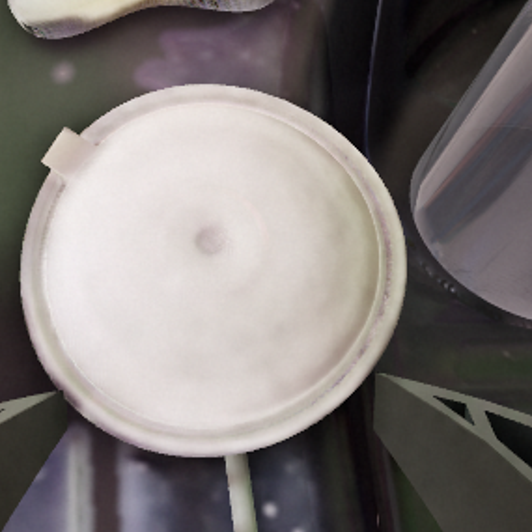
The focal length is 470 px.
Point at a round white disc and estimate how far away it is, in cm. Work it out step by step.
Pixel: (275, 308)
Edges: (20, 270), (406, 270)
Size in pixels = 406 - 20 = 386 px
Physical size ≈ 10.3 cm
Distance from the camera = focal length * physical size / size in pixels = 470 * 10.3 / 386 = 12.5 cm
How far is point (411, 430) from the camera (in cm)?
10.1
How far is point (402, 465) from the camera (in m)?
0.106
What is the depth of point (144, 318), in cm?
11.4
